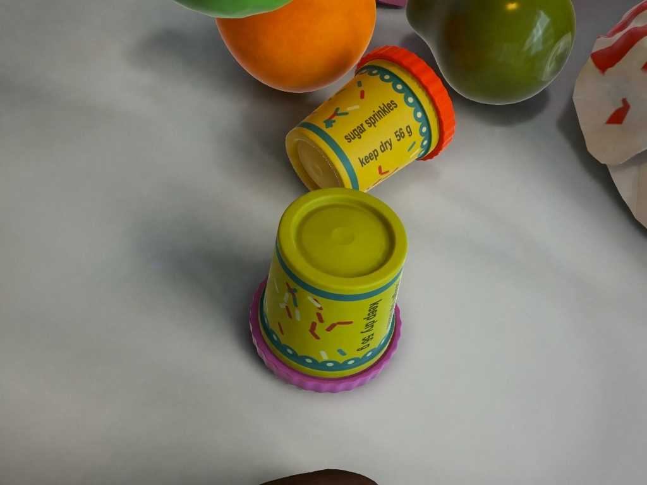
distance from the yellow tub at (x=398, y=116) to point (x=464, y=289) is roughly seven centimetres
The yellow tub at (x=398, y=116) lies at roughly twenty-two centimetres from the camera.
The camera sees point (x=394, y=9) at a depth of thirty-four centimetres.
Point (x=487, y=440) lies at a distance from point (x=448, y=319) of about five centimetres.
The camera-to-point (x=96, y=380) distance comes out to eighteen centimetres.
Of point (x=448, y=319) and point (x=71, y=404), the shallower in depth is point (x=71, y=404).
